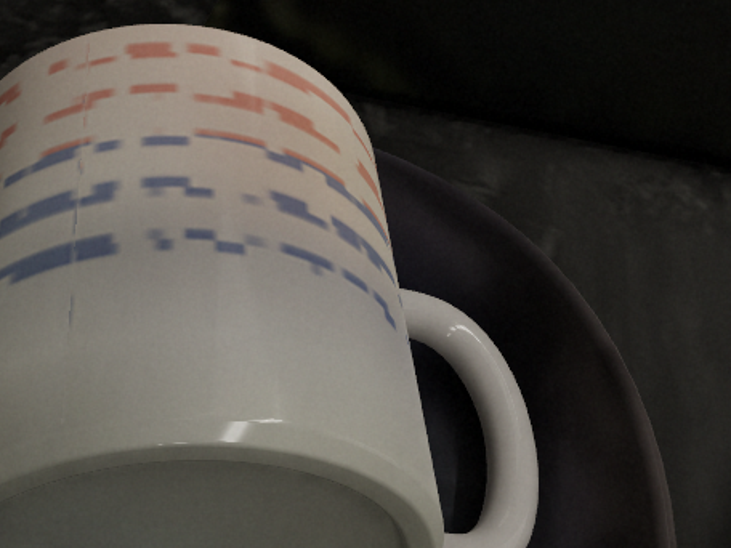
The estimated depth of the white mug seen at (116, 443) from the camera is 14.1 cm.
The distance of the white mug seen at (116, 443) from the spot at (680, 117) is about 23.2 cm.
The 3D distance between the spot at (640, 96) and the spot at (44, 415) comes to 23.5 cm.
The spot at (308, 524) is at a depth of 16.5 cm.
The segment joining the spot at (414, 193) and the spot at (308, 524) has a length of 12.0 cm.
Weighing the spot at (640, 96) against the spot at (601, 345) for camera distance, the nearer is the spot at (601, 345).
